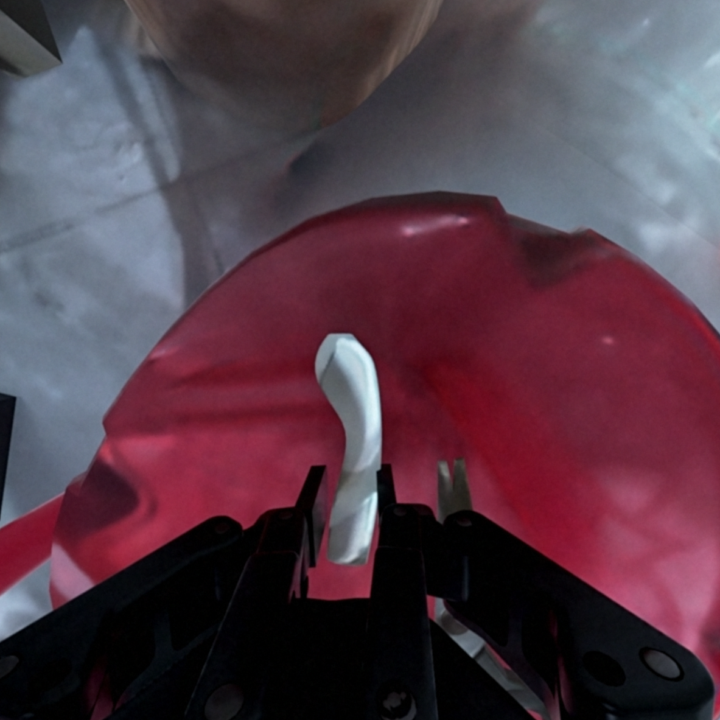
Range to the white folding knife located at (350,546)?
Answer:
Approximately 5.9 inches
Tell me the distance from the camera to the surface at (341,91).
Answer:
Approximately 10.4 inches
How far is the surface at (484,670) from where the picture was taken?
Answer:
Approximately 2.6 inches
Compare the surface at (358,402) with the surface at (10,661): which one is closer to the camera?
Answer:
The surface at (10,661)
Tell me the distance from the viewpoint to the surface at (49,691).
Answer:
Approximately 2.4 inches
Please tell me the depth of the surface at (333,473) as seen from the camera.
Answer:
Approximately 6.6 inches
How far is the surface at (87,587) from where the picture was taken?
Answer:
Approximately 6.9 inches
